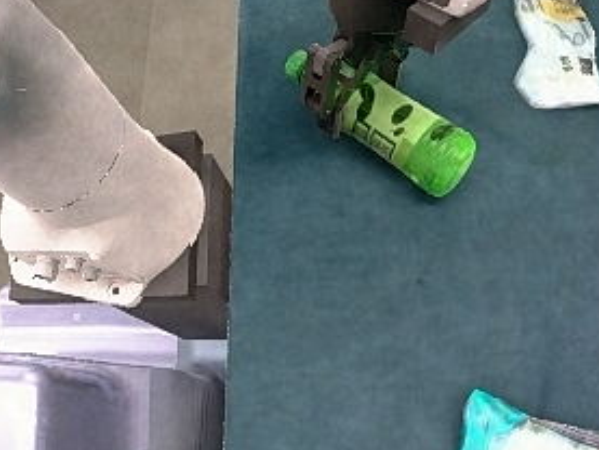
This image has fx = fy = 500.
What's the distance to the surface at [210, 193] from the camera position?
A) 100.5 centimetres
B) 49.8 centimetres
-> B)
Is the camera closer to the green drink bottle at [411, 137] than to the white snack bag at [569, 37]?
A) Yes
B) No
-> A)
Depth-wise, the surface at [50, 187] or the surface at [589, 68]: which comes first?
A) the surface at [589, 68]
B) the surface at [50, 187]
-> B)
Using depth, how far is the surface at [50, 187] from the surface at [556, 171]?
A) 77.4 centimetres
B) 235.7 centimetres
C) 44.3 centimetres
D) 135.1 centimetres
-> C)
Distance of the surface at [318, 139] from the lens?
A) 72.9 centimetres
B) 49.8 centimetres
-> B)
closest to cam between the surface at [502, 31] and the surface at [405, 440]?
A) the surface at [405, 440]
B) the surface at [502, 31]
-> A)
